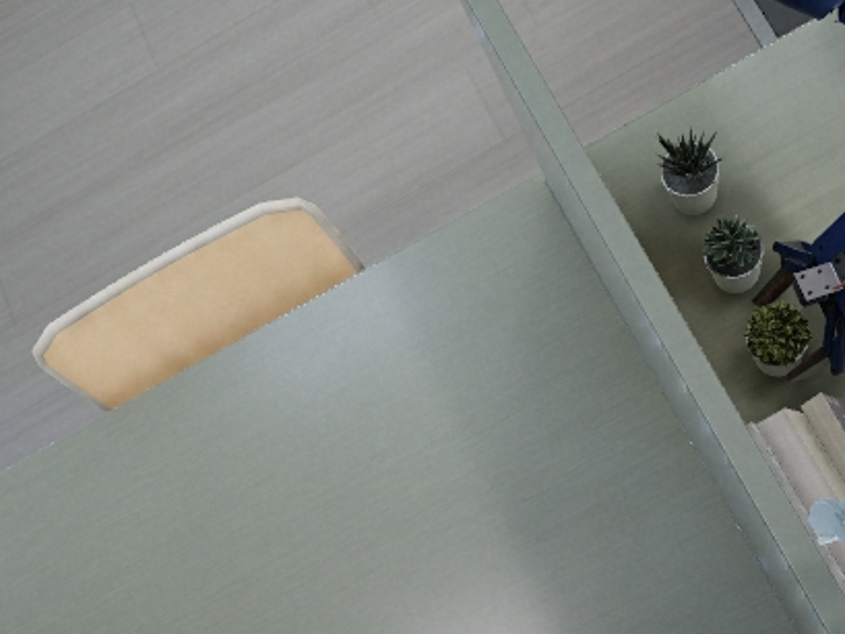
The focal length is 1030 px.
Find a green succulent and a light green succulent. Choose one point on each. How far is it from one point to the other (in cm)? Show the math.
Green succulent: pixel (732, 263), depth: about 98.9 cm
Light green succulent: pixel (773, 329), depth: about 94.7 cm
Gap in the image plane: about 7.5 cm
Depth gap = 98.9 - 94.7 = 4.2 cm
Straight-line distance = sqrt(gap in the image plane^2 + depth gap^2) = sqrt(7.5^2 + 4.2^2) = 8.6 cm
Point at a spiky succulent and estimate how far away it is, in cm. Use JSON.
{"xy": [695, 174], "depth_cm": 102.3}
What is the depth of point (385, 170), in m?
2.021
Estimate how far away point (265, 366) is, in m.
1.144
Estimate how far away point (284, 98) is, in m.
2.111
